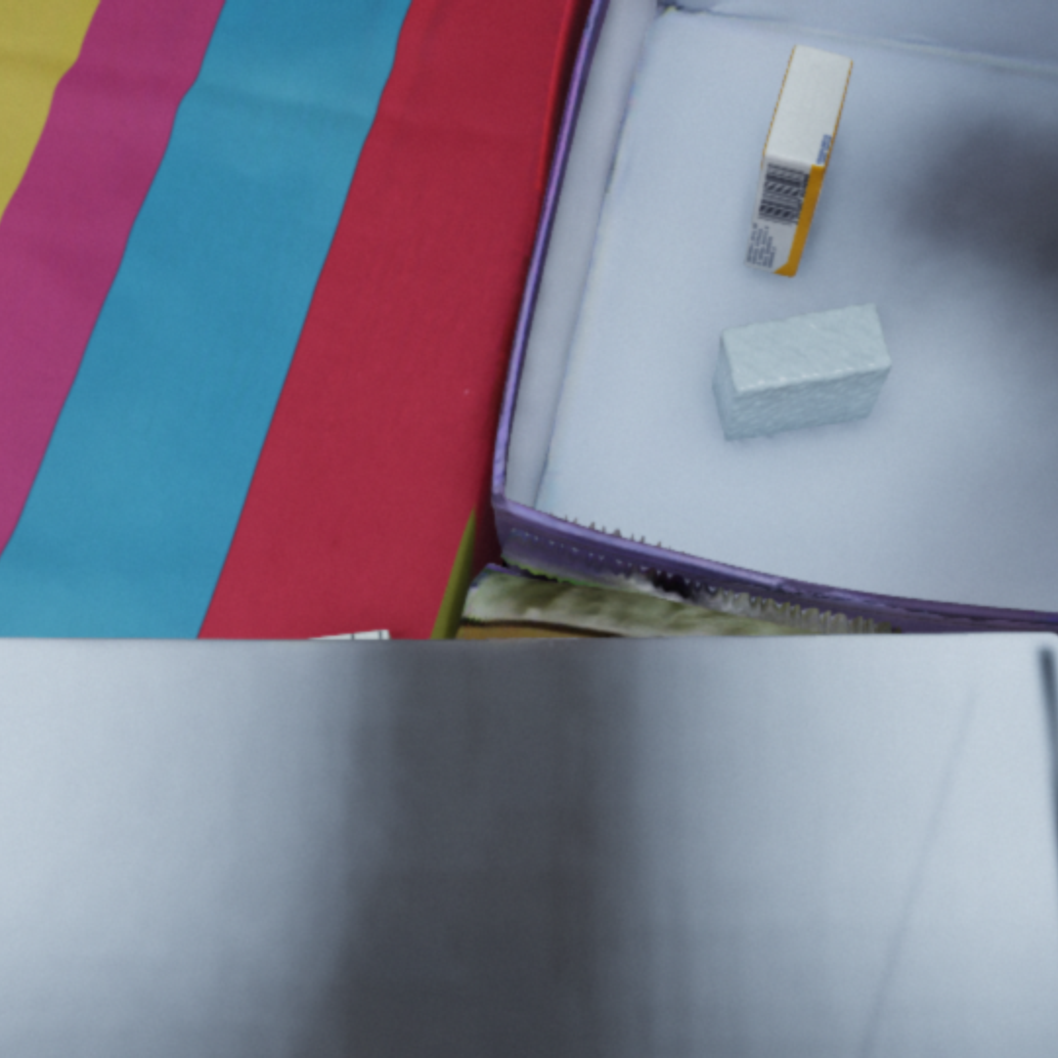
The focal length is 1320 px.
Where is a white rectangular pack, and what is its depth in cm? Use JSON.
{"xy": [794, 133], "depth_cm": 47.2}
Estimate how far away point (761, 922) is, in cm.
6.2
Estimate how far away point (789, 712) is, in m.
0.07
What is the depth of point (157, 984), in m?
0.06
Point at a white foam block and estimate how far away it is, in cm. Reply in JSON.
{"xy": [804, 366], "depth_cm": 47.3}
